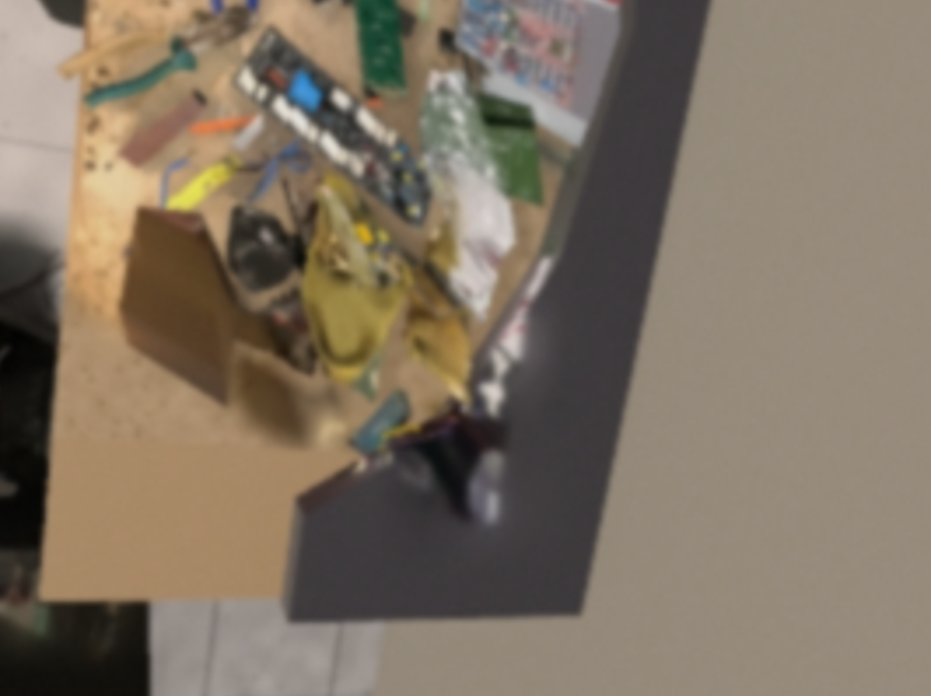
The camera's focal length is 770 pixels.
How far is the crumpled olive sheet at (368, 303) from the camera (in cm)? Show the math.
True size ≈ 19.0 cm
Edges: (301, 299), (465, 310)
Size in pixels = √((465 - 301)² + (310 - 299)²) = 164 px
Depth = focal length · true size / size in pixels = 770 · 19.0 / 164 = 89.2 cm
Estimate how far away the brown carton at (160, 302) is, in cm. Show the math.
True size ≈ 11.9 cm
Edges: (119, 298), (233, 310)
Size in pixels = √((233 - 119)² + (310 - 298)²) = 115 px
Depth = focal length · true size / size in pixels = 770 · 11.9 / 115 = 79.7 cm
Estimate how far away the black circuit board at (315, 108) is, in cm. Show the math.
True size ≈ 26.1 cm
Edges: (249, 52), (429, 203)
Size in pixels = √((429 - 249)² + (203 - 52)²) = 235 px
Depth = focal length · true size / size in pixels = 770 · 26.1 / 235 = 85.5 cm
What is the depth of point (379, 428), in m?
0.96
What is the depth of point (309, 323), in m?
0.88
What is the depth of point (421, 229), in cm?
92.7
